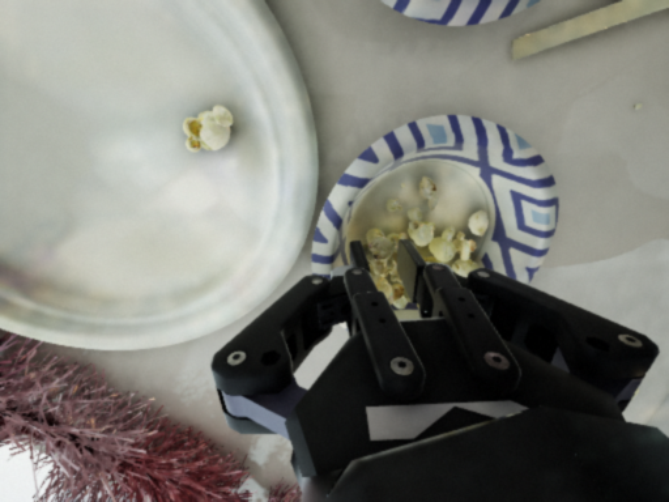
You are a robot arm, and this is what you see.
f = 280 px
How far does the popcorn @ (x=208, y=137) lie from the point of view of this shot, in millimetres?
141
How far is the spot at (x=190, y=418) from where the picture was taken, in millimetres?
238
What's nearer the camera in this picture, the spot at (x=148, y=396) or the cream fork @ (x=618, y=13)?
cream fork @ (x=618, y=13)
